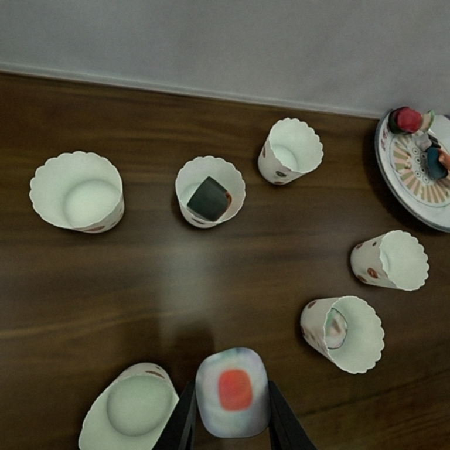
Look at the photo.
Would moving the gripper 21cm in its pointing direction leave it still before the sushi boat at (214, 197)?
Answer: no
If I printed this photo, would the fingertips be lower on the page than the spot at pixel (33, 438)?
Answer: no
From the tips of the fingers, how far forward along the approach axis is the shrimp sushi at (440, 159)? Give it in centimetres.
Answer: 22.0cm
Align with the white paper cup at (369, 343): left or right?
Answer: right
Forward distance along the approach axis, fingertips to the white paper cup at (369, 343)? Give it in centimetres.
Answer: 8.5cm
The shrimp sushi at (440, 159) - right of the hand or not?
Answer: yes
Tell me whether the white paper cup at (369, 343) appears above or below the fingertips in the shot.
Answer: above
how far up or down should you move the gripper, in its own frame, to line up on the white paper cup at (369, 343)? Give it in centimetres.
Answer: 5.8cm down
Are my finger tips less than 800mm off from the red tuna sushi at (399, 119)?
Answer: yes
